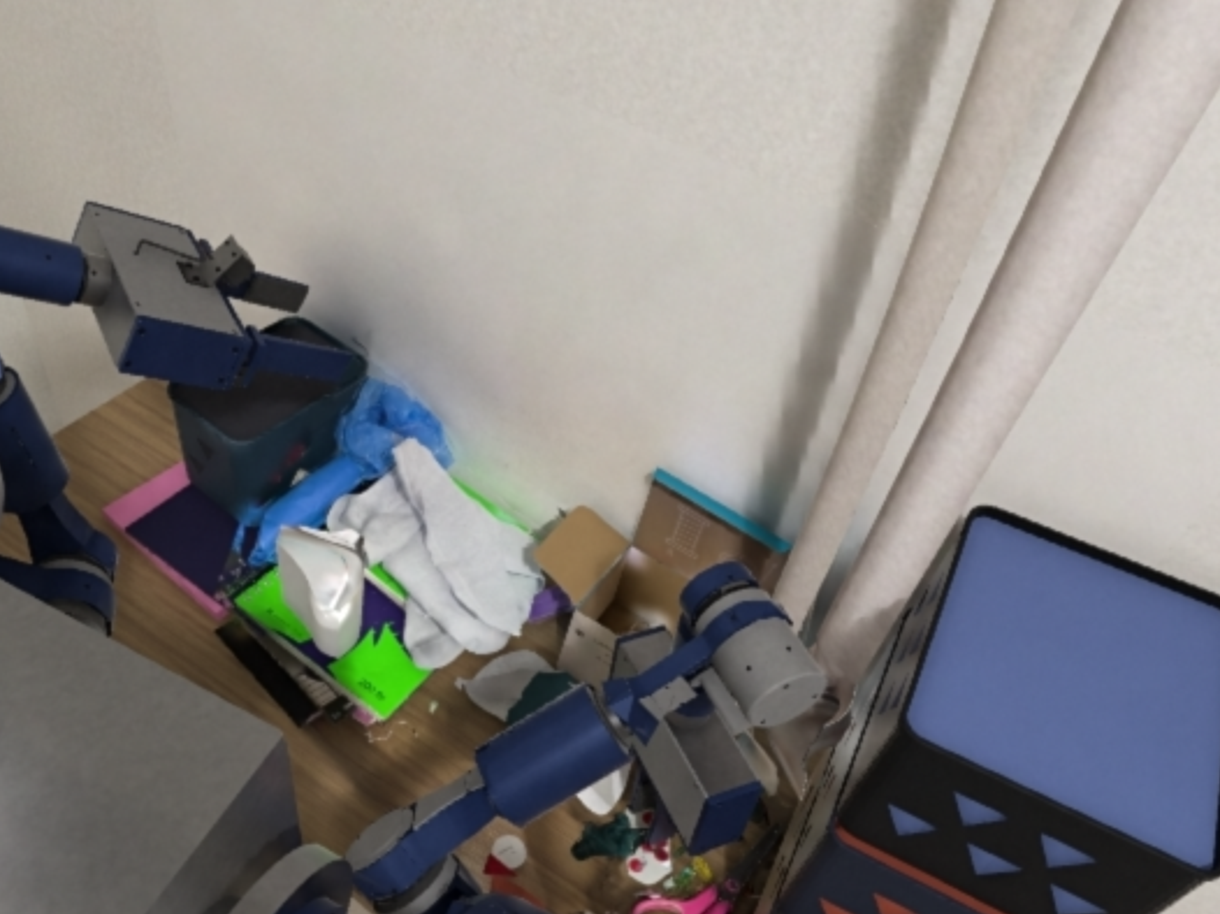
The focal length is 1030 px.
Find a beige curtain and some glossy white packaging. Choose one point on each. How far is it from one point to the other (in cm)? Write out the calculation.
Beige curtain: pixel (1177, 8), depth ~ 43.5 cm
Glossy white packaging: pixel (307, 553), depth ~ 95.2 cm
Offset in the image plane ~ 51.2 cm
Depth offset = 95.2 - 43.5 = 51.7 cm
Straight-line distance = sqrt(offset in the image plane**2 + depth offset**2) = sqrt(51.2**2 + 51.7**2) = 72.8 cm
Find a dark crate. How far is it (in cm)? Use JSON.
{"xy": [309, 432], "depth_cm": 109.1}
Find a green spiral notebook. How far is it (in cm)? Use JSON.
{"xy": [372, 685], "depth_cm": 98.4}
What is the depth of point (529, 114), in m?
0.827
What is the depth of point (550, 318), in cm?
94.2
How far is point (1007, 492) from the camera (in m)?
0.749
